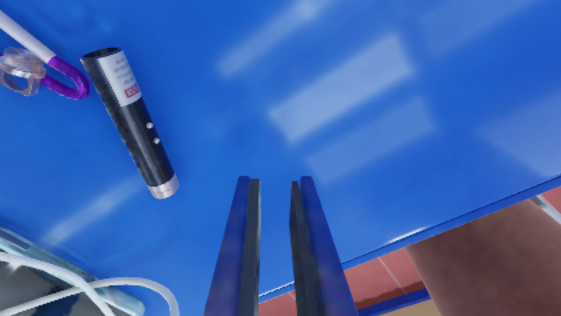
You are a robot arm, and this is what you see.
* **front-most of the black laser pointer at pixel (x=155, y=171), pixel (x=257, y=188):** Pixel (x=257, y=188)
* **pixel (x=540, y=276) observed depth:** 26 centimetres
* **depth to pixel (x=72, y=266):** 15 centimetres
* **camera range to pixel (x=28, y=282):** 15 centimetres
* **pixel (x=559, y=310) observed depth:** 24 centimetres
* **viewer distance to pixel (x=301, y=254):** 6 centimetres
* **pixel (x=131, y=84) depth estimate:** 8 centimetres
